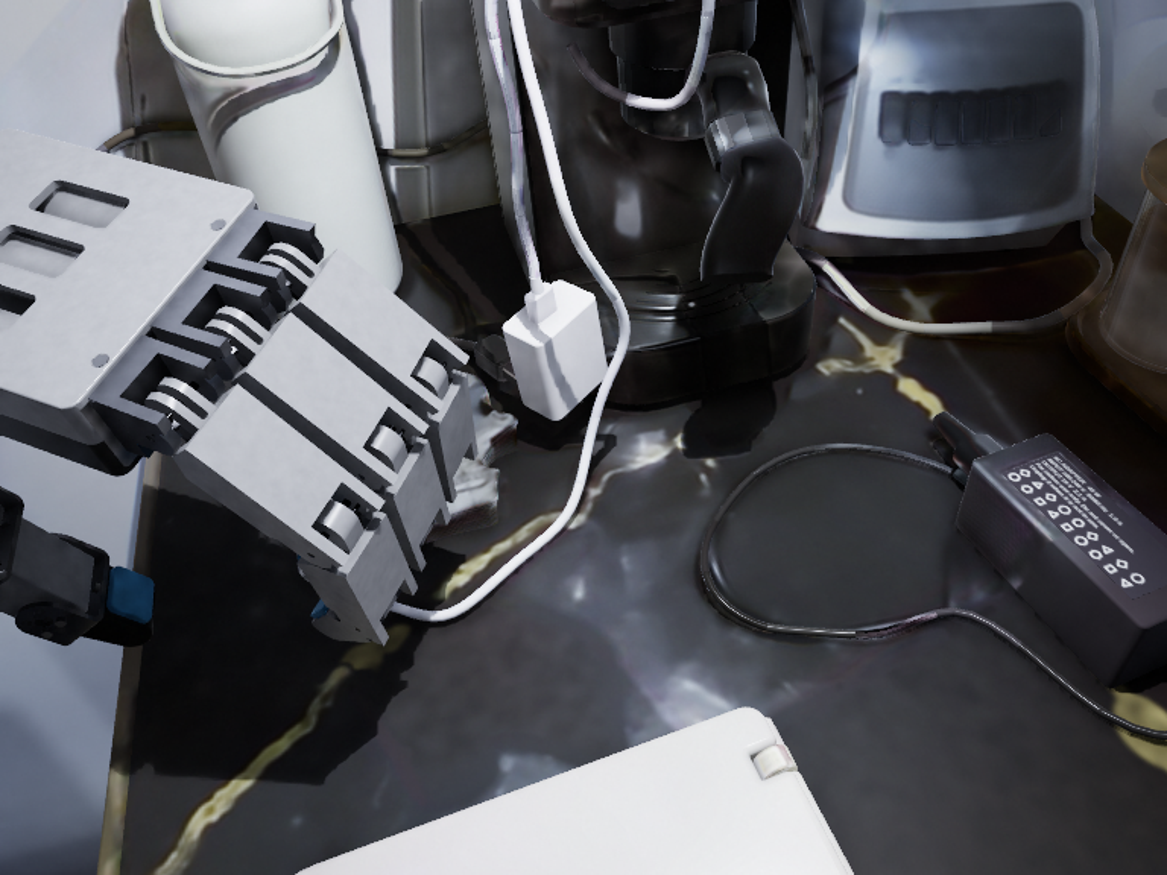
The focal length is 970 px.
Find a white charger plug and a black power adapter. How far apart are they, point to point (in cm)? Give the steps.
White charger plug: at (540, 351), depth ≈ 45.9 cm
Black power adapter: at (1029, 518), depth ≈ 40.5 cm
Difference across the image ≈ 22.1 cm
Depth difference = 45.9 - 40.5 = 5.4 cm
Straight-line distance = √(difference across the image² + depth difference²) = √(22.1² + 5.4²) = 22.8 cm
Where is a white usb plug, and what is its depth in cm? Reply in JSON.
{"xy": [544, 296], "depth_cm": 45.9}
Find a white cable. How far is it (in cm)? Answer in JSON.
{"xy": [517, 158], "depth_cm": 40.5}
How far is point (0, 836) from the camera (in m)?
1.06
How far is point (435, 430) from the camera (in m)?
0.35
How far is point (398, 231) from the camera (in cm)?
69.1
